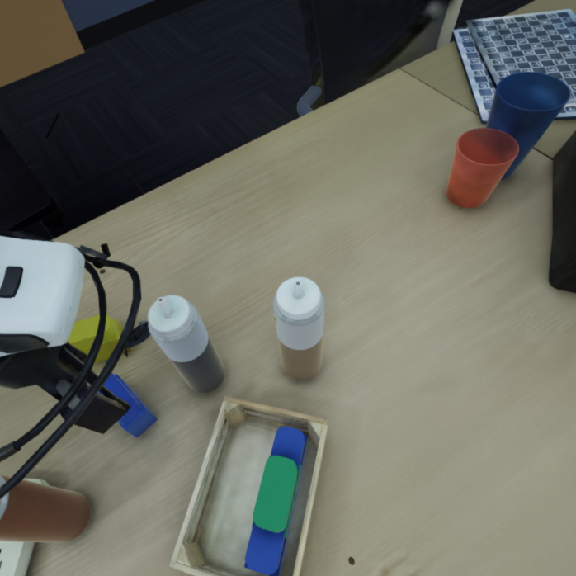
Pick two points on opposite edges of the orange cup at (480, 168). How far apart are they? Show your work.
Actual size: about 7.3 cm
Edge pixels: (454, 150), (499, 181)
Size in the image = sqrt((499 - 454)^2 + (181 - 150)^2) = 55 px
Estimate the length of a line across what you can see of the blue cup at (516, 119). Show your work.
Actual size: about 8.0 cm
Edge pixels: (492, 101), (540, 136)
Size in the image = sqrt((540 - 492)^2 + (136 - 101)^2) = 59 px
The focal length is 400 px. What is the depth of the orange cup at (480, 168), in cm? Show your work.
Depth = focal length * actual size / size in the image = 400 * 7.3 / 55 = 53.1 cm
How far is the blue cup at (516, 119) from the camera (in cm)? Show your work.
Depth = focal length * actual size / size in the image = 400 * 8.0 / 59 = 54.2 cm
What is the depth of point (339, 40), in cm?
87.6
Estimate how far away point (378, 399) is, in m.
0.456
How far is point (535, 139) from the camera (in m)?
0.533
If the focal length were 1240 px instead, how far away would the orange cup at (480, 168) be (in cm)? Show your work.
Depth = focal length * actual size / size in the image = 1240 * 7.3 / 55 = 164.6 cm
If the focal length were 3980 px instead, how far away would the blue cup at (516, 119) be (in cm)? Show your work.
Depth = focal length * actual size / size in the image = 3980 * 8.0 / 59 = 539.7 cm
